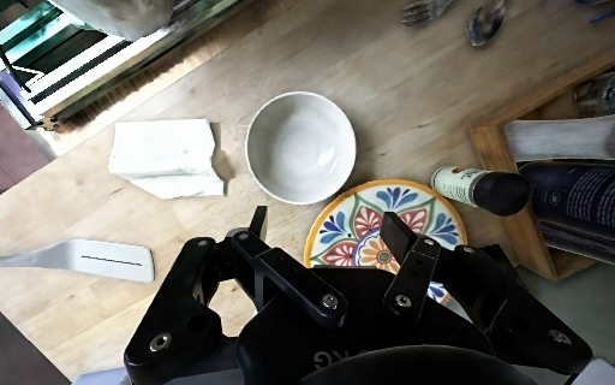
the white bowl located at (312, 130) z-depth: 319 millimetres.
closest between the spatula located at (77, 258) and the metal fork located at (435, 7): The metal fork.
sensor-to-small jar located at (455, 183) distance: 288 millimetres.
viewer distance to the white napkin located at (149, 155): 308 millimetres.
